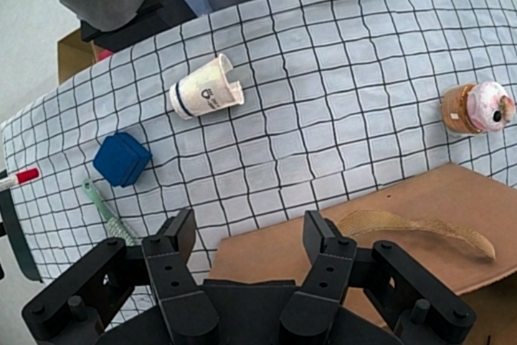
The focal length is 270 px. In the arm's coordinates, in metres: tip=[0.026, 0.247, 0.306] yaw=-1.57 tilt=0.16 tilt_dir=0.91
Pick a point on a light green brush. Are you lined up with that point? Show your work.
Light green brush: at (110, 217)
Where the gripper would land: (270, 169)
Offset right in the picture ≈ -0.283 m
Offset up in the picture ≈ -0.099 m
Picture right, in the arm's axes = (cos(yaw), sin(yaw)) = (cos(-1.57), sin(-1.57)) = (0.001, -1.000)
Picture up, in the arm's axes = (-sin(yaw), cos(yaw)) = (1.000, 0.001)
Move = offset right * picture right + offset up * picture up = -0.283 * (0.001, -1.000) + (-0.099) * (1.000, 0.001) = (-0.099, 0.283) m
Target = tip + move = (0.026, 0.247) + (-0.099, 0.283) = (-0.073, 0.530) m
Length of the move = sqrt((-0.099)^2 + 0.283^2) = 0.300 m
Lined up (within 0.02 m)? 0.300 >= 0.02, so no
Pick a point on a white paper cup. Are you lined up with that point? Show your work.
White paper cup: at (189, 103)
Where the gripper would land: (270, 169)
Offset right in the picture ≈ -0.106 m
Offset up in the picture ≈ 0.091 m
Picture right, in the arm's axes = (cos(yaw), sin(yaw)) = (cos(-1.57), sin(-1.57)) = (0.001, -1.000)
Picture up, in the arm's axes = (-sin(yaw), cos(yaw)) = (1.000, 0.001)
Move = offset right * picture right + offset up * picture up = -0.106 * (0.001, -1.000) + 0.091 * (1.000, 0.001) = (0.091, 0.106) m
Target = tip + move = (0.026, 0.247) + (0.091, 0.106) = (0.117, 0.353) m
Length of the move = sqrt(0.091^2 + 0.106^2) = 0.140 m
Lined up (within 0.02 m)? 0.140 >= 0.02, so no
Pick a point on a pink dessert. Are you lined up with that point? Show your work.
Pink dessert: at (481, 111)
Where the gripper would land: (270, 169)
Offset right in the picture ≈ 0.281 m
Offset up in the picture ≈ 0.094 m
Picture right, in the arm's axes = (cos(yaw), sin(yaw)) = (cos(-1.57), sin(-1.57)) = (0.001, -1.000)
Picture up, in the arm's axes = (-sin(yaw), cos(yaw)) = (1.000, 0.001)
Move = offset right * picture right + offset up * picture up = 0.281 * (0.001, -1.000) + 0.094 * (1.000, 0.001) = (0.094, -0.281) m
Target = tip + move = (0.026, 0.247) + (0.094, -0.281) = (0.120, -0.034) m
Length of the move = sqrt(0.094^2 + (-0.281)^2) = 0.296 m
Lined up (within 0.02 m)? 0.296 >= 0.02, so no
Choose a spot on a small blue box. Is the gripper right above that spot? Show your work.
Small blue box: at (125, 156)
Where the gripper would land: (270, 169)
Offset right in the picture ≈ -0.205 m
Offset up in the picture ≈ 0.018 m
Picture right, in the arm's axes = (cos(yaw), sin(yaw)) = (cos(-1.57), sin(-1.57)) = (0.001, -1.000)
Picture up, in the arm's axes = (-sin(yaw), cos(yaw)) = (1.000, 0.001)
Move = offset right * picture right + offset up * picture up = -0.205 * (0.001, -1.000) + 0.018 * (1.000, 0.001) = (0.018, 0.205) m
Target = tip + move = (0.026, 0.247) + (0.018, 0.205) = (0.044, 0.452) m
Length of the move = sqrt(0.018^2 + 0.205^2) = 0.206 m
Lined up (within 0.02 m)? 0.206 >= 0.02, so no
